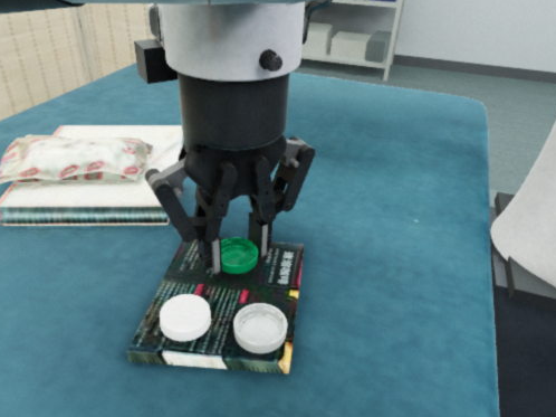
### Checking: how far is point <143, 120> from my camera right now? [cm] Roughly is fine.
About 67 centimeters.

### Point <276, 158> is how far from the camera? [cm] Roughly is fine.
About 33 centimeters.

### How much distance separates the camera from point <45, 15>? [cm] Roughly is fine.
About 96 centimeters.

